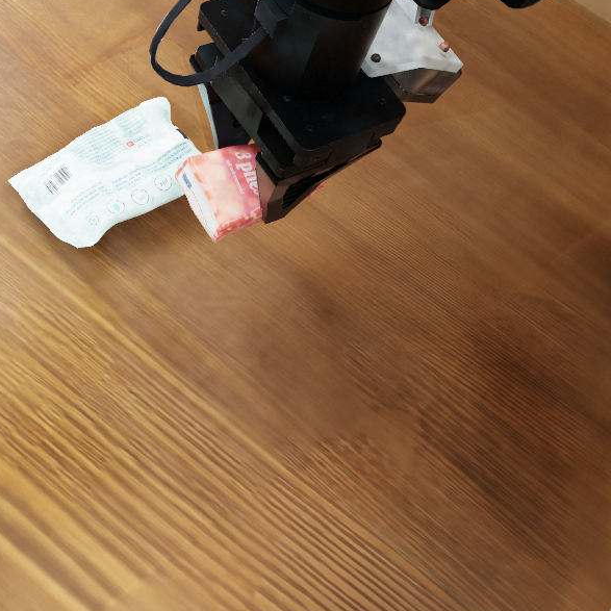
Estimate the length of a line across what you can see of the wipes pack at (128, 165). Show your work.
Actual size ~ 11.4 cm
Edges: (38, 216), (185, 135)
Size in the image = sqrt((185 - 38)**2 + (216 - 135)**2) = 168 px
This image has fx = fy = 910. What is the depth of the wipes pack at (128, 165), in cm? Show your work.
Distance = focal length * actual size / size in the image = 910 * 11.4 / 168 = 61.8 cm
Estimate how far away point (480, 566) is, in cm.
54.5
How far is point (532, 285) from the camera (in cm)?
64.7
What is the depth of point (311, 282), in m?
0.618
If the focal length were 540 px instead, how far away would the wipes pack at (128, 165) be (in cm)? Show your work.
Distance = focal length * actual size / size in the image = 540 * 11.4 / 168 = 36.6 cm
